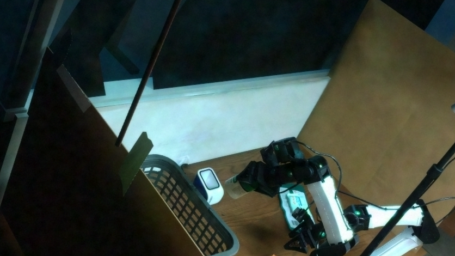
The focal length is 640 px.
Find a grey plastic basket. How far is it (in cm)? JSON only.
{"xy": [233, 249], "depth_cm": 185.5}
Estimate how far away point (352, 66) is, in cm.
286.1
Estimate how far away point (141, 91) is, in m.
1.385
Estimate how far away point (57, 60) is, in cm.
168.6
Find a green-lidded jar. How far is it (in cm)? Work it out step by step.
Location: (234, 191)
Edges: (230, 178), (240, 196)
Size in pixels = sqrt((240 - 230)^2 + (196 - 178)^2) = 21 px
Actual size: about 6.4 cm
Depth = focal length * actual size / size in pixels = 640 * 6.4 / 21 = 195.0 cm
